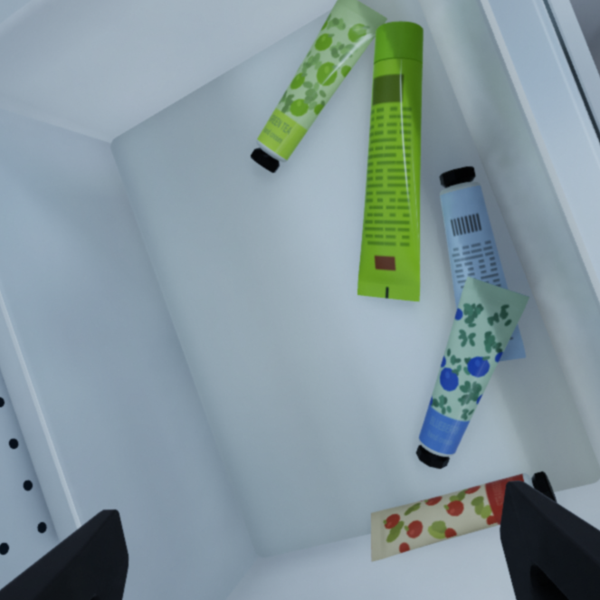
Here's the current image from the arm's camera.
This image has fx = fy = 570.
| distance camera to the large bright green tube at (391, 132) | 0.336 m. |
| range the small pale green tube at (290, 126) to the small light blue tube at (475, 252) | 0.140 m. |
| depth reading for the small light blue tube at (475, 252) | 0.327 m. |
| true distance pixel (386, 521) to the large bright green tube at (391, 132) | 0.244 m. |
| farther from lens, pixel (112, 369) or pixel (529, 202) | Pixel (112, 369). |
